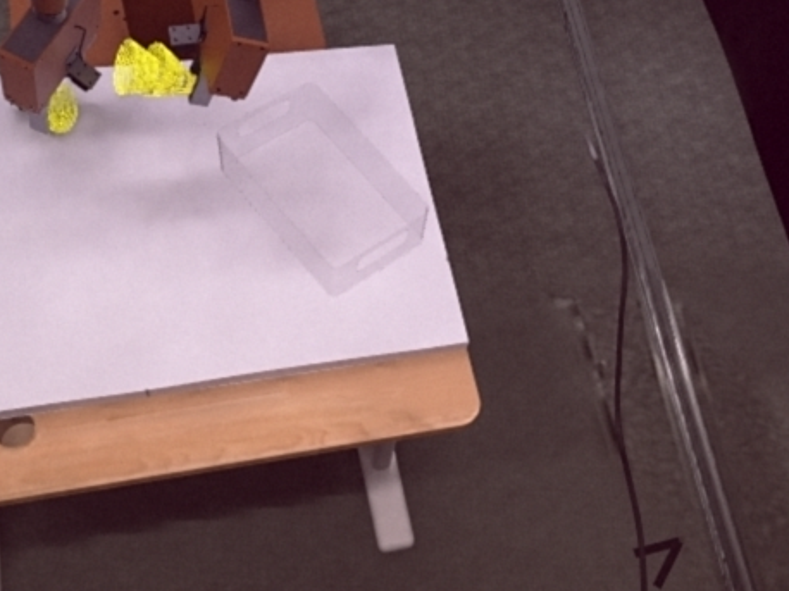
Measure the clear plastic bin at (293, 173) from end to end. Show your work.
Actual span: about 26.8 cm
Edges: (256, 108), (390, 263)
Span in pixels = sqrt((390 - 256)^2 + (263 - 108)^2) = 205 px
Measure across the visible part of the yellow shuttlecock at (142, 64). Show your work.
Actual span: about 4.9 cm
Edges: (140, 46), (145, 91)
Span in pixels = sqrt((145 - 140)^2 + (91 - 46)^2) = 45 px
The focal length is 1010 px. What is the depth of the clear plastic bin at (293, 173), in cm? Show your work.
Depth = focal length * actual span / span in pixels = 1010 * 26.8 / 205 = 132.0 cm
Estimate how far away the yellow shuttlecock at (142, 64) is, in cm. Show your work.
Depth = focal length * actual span / span in pixels = 1010 * 4.9 / 45 = 110.0 cm
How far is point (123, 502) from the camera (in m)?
1.751
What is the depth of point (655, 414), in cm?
197.0
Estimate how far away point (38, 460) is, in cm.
116.0
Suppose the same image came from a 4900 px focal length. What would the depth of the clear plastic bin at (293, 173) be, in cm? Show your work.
Depth = focal length * actual span / span in pixels = 4900 * 26.8 / 205 = 640.6 cm
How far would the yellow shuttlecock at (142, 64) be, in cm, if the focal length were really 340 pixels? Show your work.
Depth = focal length * actual span / span in pixels = 340 * 4.9 / 45 = 37.0 cm
